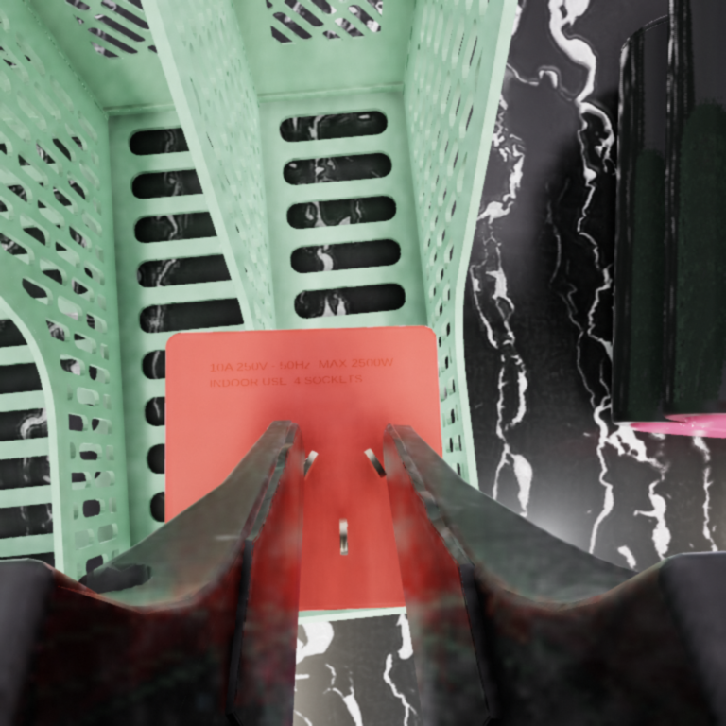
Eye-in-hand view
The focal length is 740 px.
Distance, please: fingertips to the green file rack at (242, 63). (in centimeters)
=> 24.1
